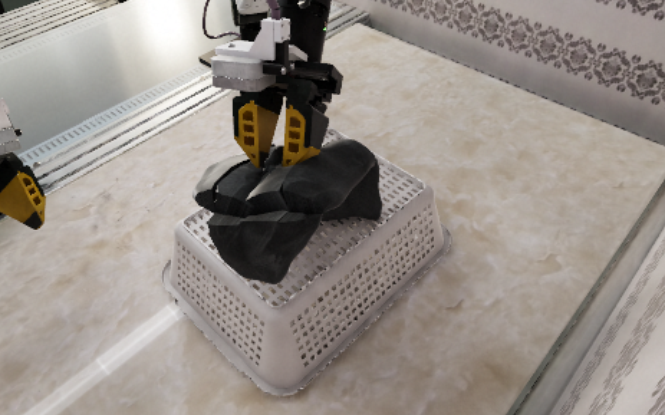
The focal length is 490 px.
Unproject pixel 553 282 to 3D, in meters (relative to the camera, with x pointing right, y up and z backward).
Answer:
(0.292, -0.099, -0.652)

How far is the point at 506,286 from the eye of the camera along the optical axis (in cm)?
64.6

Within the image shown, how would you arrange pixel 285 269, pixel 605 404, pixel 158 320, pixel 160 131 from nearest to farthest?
1. pixel 605 404
2. pixel 285 269
3. pixel 158 320
4. pixel 160 131

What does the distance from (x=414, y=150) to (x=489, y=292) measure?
11.60 inches

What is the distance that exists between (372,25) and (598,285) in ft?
2.631

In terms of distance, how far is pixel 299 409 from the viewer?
531 mm

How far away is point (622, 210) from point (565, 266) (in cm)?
15.7

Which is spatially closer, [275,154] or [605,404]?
[605,404]

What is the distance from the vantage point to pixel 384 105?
0.927 m

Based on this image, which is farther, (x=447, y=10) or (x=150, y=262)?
(x=447, y=10)

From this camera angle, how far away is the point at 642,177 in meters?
0.792

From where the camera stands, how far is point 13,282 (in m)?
0.646

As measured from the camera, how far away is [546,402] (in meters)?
0.559

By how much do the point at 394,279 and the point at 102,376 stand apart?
369mm

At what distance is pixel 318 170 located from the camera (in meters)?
0.451

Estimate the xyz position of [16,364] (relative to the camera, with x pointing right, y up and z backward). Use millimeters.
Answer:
(-377, -187, -564)

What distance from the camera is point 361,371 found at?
56.3cm

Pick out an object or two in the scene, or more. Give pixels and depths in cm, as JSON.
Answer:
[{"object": "white plastic basket", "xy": [277, 339], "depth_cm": 51.0}]
